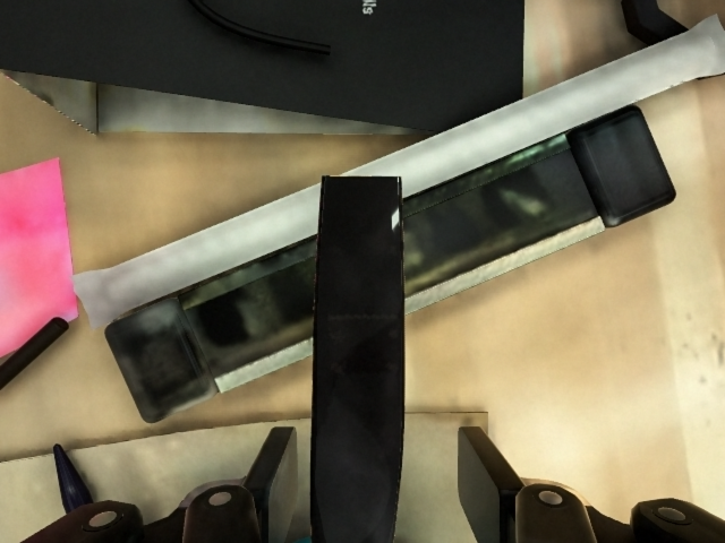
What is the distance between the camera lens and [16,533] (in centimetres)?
16.8

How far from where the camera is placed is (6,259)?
0.551 feet

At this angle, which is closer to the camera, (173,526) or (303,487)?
(173,526)

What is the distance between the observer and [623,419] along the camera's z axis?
0.578 ft

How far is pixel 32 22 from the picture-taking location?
0.114 m

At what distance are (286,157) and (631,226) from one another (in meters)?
0.142

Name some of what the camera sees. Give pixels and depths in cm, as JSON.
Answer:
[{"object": "wrapped straw", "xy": [640, 68], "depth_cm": 15.4}, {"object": "black spoon", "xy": [355, 342], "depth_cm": 9.6}, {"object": "thin black stick", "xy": [52, 335], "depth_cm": 16.1}, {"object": "dark pen", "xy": [71, 492], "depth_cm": 16.0}, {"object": "spirit level", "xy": [582, 203], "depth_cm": 16.0}]

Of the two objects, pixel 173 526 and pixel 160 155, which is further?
pixel 160 155

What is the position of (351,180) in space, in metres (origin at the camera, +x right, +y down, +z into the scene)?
(-0.002, -0.018, 0.085)

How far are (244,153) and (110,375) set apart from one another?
0.337 ft

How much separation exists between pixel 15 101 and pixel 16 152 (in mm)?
20

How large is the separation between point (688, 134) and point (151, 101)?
0.707 ft

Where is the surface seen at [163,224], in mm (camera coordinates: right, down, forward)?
(-79, -19, 170)

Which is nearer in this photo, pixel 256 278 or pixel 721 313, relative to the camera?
pixel 256 278

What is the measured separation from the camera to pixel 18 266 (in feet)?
0.552

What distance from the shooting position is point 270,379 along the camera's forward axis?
0.172 m

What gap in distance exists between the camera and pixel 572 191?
0.160 metres

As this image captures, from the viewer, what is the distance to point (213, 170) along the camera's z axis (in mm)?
170
